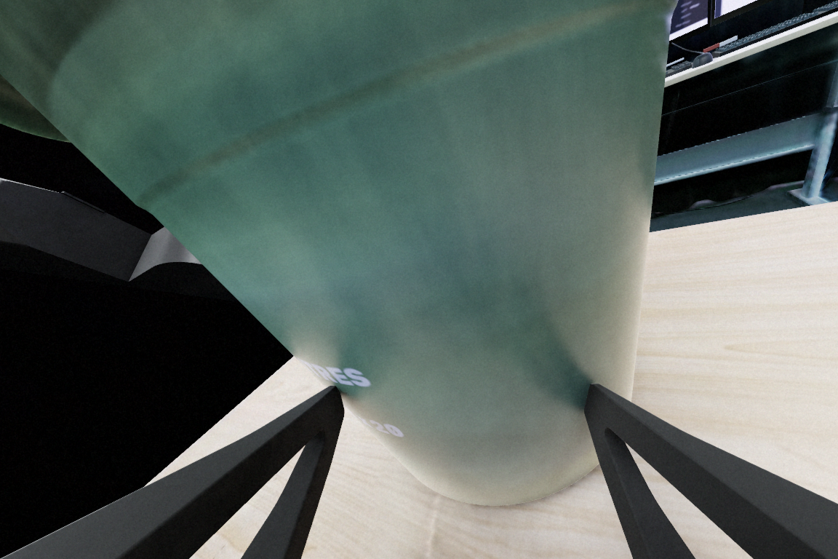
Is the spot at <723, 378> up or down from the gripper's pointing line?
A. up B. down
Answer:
B.
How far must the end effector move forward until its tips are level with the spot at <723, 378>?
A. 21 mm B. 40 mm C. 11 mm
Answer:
B.
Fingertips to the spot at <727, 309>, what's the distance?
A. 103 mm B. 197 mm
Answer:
B.
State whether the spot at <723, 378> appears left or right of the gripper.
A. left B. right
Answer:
B.
